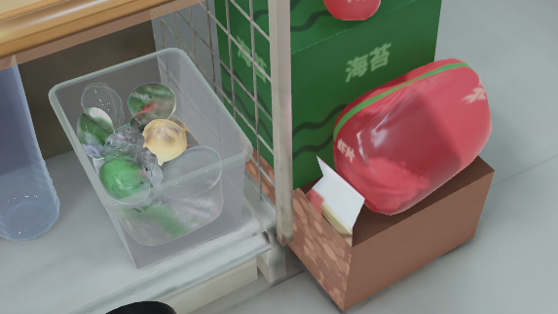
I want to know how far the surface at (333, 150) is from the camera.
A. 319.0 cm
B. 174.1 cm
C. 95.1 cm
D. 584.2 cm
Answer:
C. 95.1 cm
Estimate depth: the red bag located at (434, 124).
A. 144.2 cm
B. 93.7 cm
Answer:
B. 93.7 cm
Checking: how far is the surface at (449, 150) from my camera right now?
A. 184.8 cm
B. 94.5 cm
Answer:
B. 94.5 cm
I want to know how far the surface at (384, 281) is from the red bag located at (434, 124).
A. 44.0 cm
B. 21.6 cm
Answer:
B. 21.6 cm
